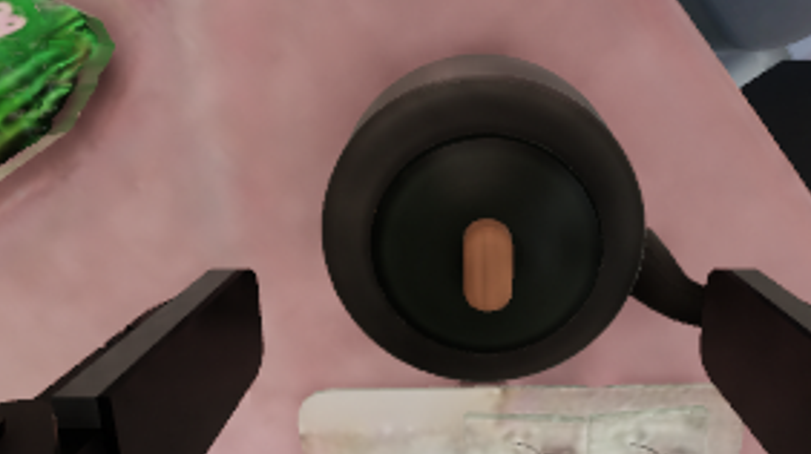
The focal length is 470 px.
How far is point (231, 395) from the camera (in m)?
0.080
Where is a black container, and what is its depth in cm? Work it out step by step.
Position in the image: (651, 271)
Opposite edges: (450, 57), (542, 370)
Size in pixels = √((542 − 450)² + (370 − 57)²) = 326 px
Real size ≈ 9.1 cm
Depth = focal length × real size ÷ size in pixels = 470 × 9.1 ÷ 326 = 13.1 cm
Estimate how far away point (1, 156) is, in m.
0.155
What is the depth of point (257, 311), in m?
0.090
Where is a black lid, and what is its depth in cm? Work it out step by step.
Position in the image: (444, 219)
Opposite edges: (370, 242), (603, 242)
Size in pixels = 603 − 370 = 233 px
Real size ≈ 5.9 cm
Depth = focal length × real size ÷ size in pixels = 470 × 5.9 ÷ 233 = 11.9 cm
